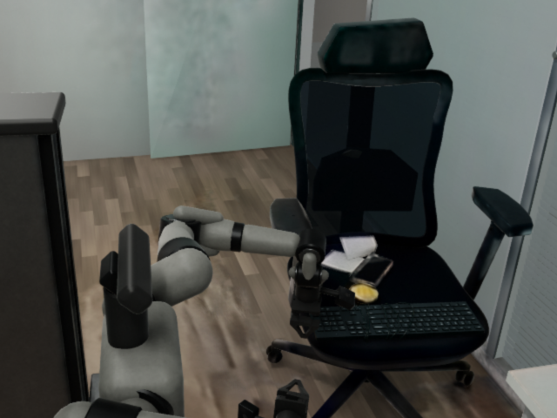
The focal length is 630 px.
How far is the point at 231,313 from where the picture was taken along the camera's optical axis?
2442 mm

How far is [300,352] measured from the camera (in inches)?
82.69

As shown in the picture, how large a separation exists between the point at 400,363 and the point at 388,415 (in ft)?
1.56

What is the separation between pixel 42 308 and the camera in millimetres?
821

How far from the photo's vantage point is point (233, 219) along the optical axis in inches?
122.62

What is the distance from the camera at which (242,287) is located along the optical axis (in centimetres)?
260.1

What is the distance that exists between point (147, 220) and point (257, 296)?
31.90 inches

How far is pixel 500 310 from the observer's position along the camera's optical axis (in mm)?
2102

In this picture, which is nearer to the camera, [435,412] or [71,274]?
[71,274]

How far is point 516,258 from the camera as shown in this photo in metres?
2.00

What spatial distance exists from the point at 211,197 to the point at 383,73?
1664 millimetres

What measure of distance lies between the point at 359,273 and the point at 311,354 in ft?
1.25

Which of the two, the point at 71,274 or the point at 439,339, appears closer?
the point at 71,274

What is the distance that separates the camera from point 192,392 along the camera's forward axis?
6.767ft

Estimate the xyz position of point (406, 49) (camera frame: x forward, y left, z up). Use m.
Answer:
(1.810, -0.366, 0.459)

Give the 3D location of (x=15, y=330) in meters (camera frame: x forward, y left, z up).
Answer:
(0.828, 0.347, -0.160)

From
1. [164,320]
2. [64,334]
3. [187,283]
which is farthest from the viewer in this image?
[187,283]
